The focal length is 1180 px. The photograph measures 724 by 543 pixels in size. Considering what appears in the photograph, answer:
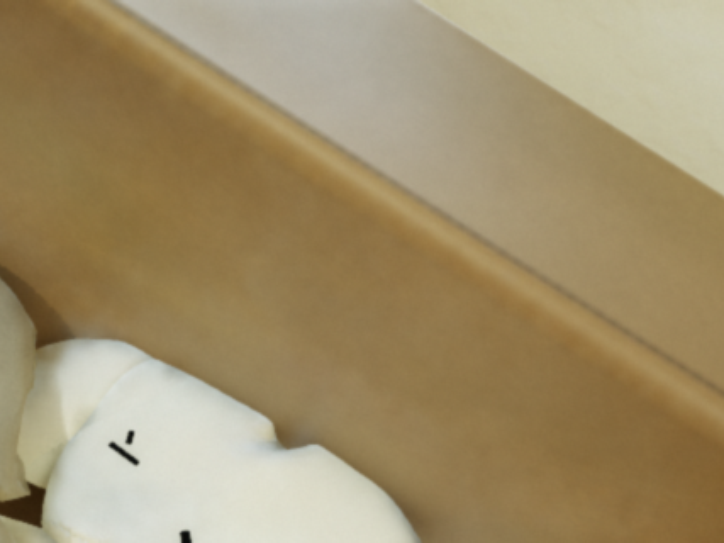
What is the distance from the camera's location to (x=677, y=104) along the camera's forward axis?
0.593 meters

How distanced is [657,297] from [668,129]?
0.205 meters

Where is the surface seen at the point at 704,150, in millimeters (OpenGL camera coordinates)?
(175, 62, -601)

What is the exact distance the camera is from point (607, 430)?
435 millimetres

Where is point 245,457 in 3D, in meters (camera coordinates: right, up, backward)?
(-0.053, -0.085, -0.538)

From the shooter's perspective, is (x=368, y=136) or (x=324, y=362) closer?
(x=368, y=136)

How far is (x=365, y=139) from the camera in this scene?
0.428 m

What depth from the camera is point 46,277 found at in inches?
22.21

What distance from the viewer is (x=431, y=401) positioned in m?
0.476

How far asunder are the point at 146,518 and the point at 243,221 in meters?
0.157

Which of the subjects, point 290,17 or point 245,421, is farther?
point 245,421

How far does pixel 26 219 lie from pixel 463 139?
216 millimetres

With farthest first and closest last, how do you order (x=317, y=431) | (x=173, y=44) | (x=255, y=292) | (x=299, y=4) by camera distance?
(x=317, y=431) > (x=255, y=292) > (x=299, y=4) > (x=173, y=44)

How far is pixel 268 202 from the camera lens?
44.5 cm

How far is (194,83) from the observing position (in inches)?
16.82

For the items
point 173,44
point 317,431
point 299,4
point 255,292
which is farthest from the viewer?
point 317,431

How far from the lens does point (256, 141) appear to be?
427 mm

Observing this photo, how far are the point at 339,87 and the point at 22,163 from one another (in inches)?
6.19

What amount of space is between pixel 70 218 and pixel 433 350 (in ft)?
0.581

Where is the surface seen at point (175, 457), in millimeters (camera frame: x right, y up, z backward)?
(-86, -85, -543)

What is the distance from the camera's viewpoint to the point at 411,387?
18.78 inches

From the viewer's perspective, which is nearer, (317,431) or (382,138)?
(382,138)

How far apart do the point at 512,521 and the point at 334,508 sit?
0.082 meters
